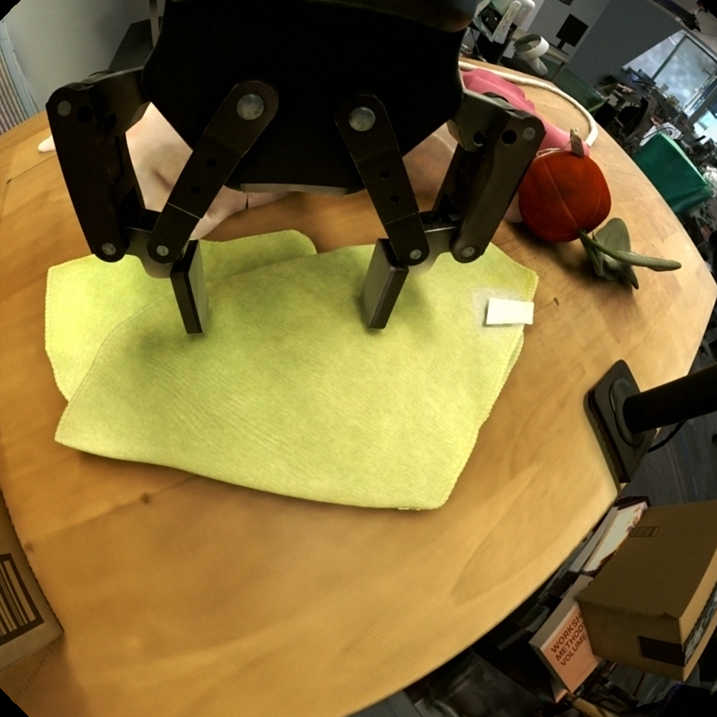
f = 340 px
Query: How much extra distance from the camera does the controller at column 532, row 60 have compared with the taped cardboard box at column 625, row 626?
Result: 16.8 cm
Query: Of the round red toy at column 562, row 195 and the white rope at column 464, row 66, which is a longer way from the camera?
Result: the white rope
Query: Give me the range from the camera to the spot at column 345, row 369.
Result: 14.1 cm
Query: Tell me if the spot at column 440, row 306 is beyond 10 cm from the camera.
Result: yes
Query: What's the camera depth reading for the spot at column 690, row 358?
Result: 26.3 cm
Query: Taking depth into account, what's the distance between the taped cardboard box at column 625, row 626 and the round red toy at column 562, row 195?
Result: 69.1 cm
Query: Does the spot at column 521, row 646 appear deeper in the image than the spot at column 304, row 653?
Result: yes
